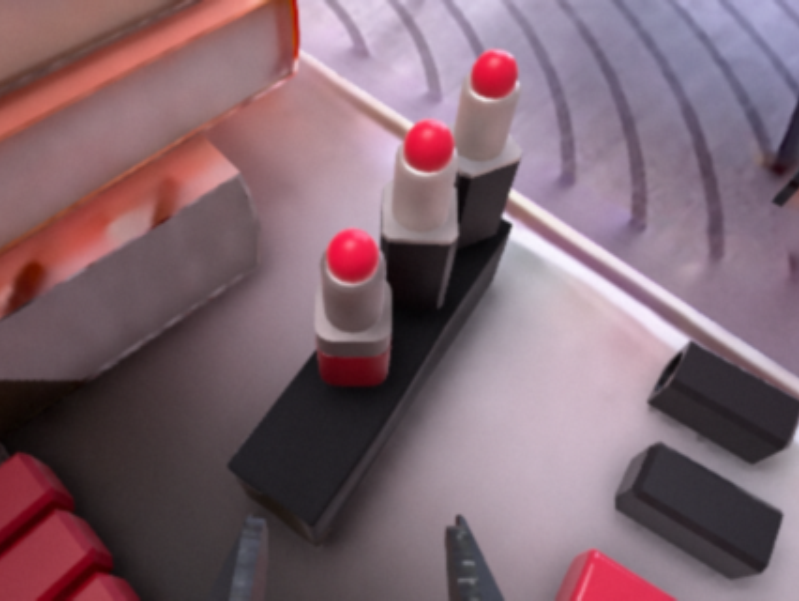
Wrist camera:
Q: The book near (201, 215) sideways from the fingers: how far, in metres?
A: left 0.052
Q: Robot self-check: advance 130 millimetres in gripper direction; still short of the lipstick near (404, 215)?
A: No
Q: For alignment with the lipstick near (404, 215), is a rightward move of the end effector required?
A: Yes
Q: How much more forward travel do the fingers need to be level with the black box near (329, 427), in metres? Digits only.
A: 0.049
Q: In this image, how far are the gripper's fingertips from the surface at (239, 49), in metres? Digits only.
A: 0.154
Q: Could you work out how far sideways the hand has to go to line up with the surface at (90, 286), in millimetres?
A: left 84
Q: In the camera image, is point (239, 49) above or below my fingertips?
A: Above
